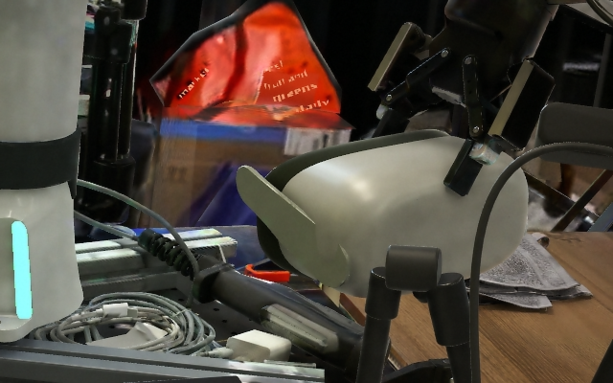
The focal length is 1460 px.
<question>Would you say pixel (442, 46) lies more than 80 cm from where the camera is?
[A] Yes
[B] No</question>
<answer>A</answer>
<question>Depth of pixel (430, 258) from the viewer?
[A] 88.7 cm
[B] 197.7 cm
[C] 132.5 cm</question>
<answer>A</answer>
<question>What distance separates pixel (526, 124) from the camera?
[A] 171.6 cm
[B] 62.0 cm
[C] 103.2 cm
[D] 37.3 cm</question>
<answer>C</answer>
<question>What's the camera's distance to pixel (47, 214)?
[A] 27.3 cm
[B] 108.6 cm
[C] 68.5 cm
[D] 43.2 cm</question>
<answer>B</answer>
